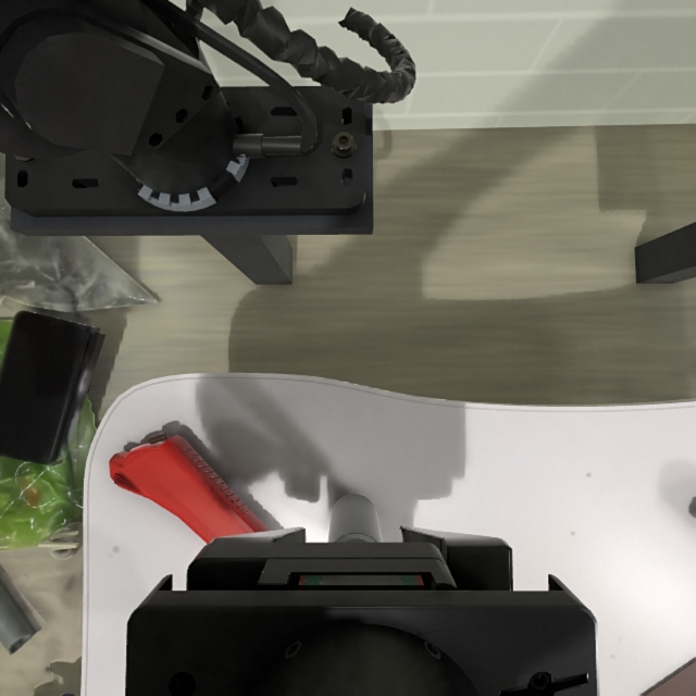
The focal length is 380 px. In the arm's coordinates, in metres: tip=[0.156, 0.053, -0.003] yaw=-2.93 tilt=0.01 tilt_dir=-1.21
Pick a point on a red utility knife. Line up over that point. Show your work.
Red utility knife: pixel (184, 470)
Going straight down, the gripper lands at: (353, 513)
Gap right in the image ≈ -0.088 m
Gap up in the image ≈ 0.028 m
Image right, in the arm's axes = (cos(yaw), sin(yaw)) = (cos(-2.93), sin(-2.93)) = (-0.978, -0.210)
Image up, in the arm's axes = (-sin(yaw), cos(yaw)) = (0.210, -0.978)
Move = gap right × image right + gap up × image up = -0.088 × (-0.978, -0.210) + 0.028 × (0.210, -0.978) = (0.092, -0.009) m
New position = tip + move = (0.156, 0.053) + (0.092, -0.009) = (0.248, 0.044) m
Distance to move = √(0.092² + (-0.009)²) = 0.092 m
Lined up before the move (within 0.02 m)? 0.092 ≥ 0.02, so no
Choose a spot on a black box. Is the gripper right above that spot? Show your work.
Black box: pixel (41, 413)
Going straight down, the gripper lands at: (353, 513)
Gap right in the image ≈ -0.325 m
Gap up in the image ≈ 0.033 m
Image right, in the arm's axes = (cos(yaw), sin(yaw)) = (cos(-2.93), sin(-2.93)) = (-0.978, -0.210)
Image up, in the arm's axes = (-sin(yaw), cos(yaw)) = (0.210, -0.978)
Move = gap right × image right + gap up × image up = -0.325 × (-0.978, -0.210) + 0.033 × (0.210, -0.978) = (0.325, 0.036) m
New position = tip + move = (0.156, 0.053) + (0.325, 0.036) = (0.481, 0.089) m
Distance to move = √(0.325² + 0.036²) = 0.327 m
Lined up (within 0.02 m)? 0.327 ≥ 0.02, so no
